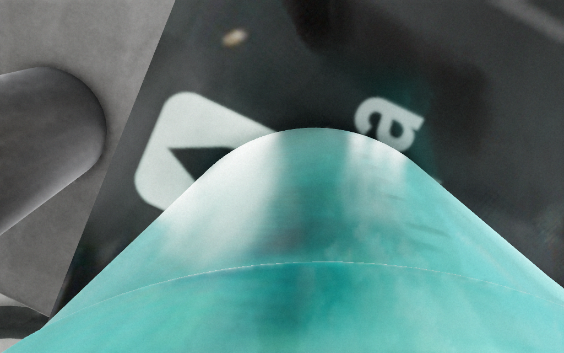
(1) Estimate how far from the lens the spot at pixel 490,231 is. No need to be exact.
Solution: 12 cm
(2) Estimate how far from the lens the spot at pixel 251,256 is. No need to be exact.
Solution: 8 cm
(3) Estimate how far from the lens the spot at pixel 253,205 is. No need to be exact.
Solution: 11 cm
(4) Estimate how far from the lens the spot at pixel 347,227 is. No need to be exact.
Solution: 9 cm
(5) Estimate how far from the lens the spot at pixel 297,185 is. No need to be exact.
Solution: 12 cm
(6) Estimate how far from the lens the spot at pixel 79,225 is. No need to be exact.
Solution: 67 cm
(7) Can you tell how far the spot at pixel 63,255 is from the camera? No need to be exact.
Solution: 68 cm
